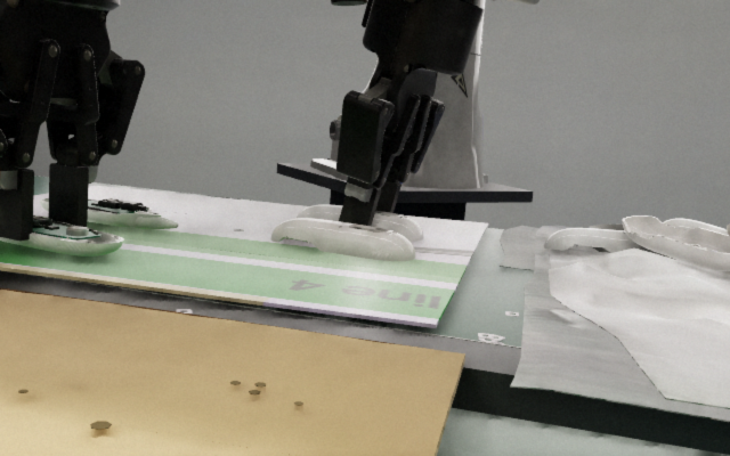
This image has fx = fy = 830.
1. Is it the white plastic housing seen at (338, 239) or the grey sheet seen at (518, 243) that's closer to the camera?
white plastic housing
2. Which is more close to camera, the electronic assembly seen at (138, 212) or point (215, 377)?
point (215, 377)
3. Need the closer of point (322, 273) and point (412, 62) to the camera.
point (322, 273)
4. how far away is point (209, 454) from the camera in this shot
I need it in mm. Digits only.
225
